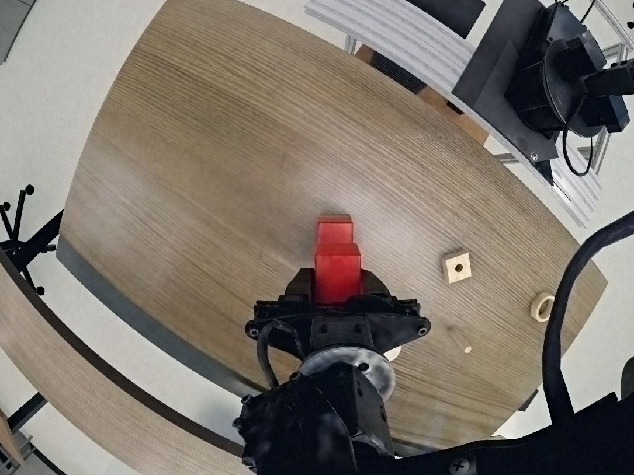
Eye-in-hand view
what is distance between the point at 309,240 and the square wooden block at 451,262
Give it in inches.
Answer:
Straight line: 6.2 inches.
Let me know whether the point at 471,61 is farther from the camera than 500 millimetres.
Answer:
no
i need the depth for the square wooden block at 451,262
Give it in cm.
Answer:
I'd say 29.2 centimetres.
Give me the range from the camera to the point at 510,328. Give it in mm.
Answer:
Depth: 325 millimetres.
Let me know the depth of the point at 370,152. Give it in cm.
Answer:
About 28.6 centimetres from the camera.
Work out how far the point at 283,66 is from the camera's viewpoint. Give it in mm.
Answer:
269 millimetres.
